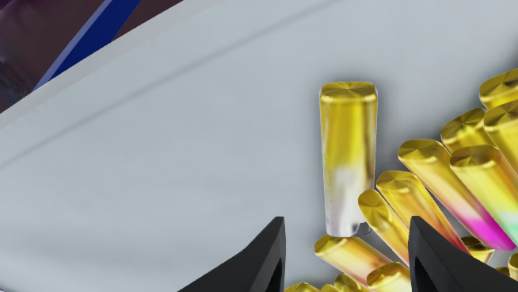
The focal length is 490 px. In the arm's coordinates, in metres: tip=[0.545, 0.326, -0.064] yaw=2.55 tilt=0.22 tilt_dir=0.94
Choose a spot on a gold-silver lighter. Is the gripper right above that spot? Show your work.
Gold-silver lighter: pixel (340, 173)
Going straight down, the gripper lands at: (346, 166)
Gap right in the image ≈ -0.002 m
Gap up in the image ≈ -0.004 m
Image right, in the arm's axes = (cos(yaw), sin(yaw)) = (cos(2.55), sin(2.55)) = (-0.830, 0.558)
Image up, in the arm's axes = (-sin(yaw), cos(yaw)) = (-0.558, -0.830)
Move = gap right · image right + gap up · image up = -0.002 · (-0.830, 0.558) + (-0.004) · (-0.558, -0.830) = (0.004, 0.002) m
Goal = tip + move = (0.545, 0.326) + (0.004, 0.002) = (0.549, 0.328) m
Distance to move = √(0.004² + 0.002²) = 0.004 m
Lined up (within 0.02 m)? 0.004 < 0.02, so yes
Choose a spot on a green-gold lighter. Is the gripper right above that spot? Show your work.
Green-gold lighter: pixel (512, 193)
Going straight down, the gripper lands at: (346, 166)
Gap right in the image ≈ 0.064 m
Gap up in the image ≈ 0.000 m
Image right, in the arm's axes = (cos(yaw), sin(yaw)) = (cos(2.55), sin(2.55)) = (-0.830, 0.558)
Image up, in the arm's axes = (-sin(yaw), cos(yaw)) = (-0.558, -0.830)
Move = gap right · image right + gap up · image up = 0.064 · (-0.830, 0.558) + 0.000 · (-0.558, -0.830) = (-0.053, 0.036) m
Goal = tip + move = (0.545, 0.326) + (-0.053, 0.036) = (0.492, 0.362) m
Distance to move = √((-0.053)² + 0.036²) = 0.064 m
Lined up (within 0.02 m)? 0.064 ≥ 0.02, so no
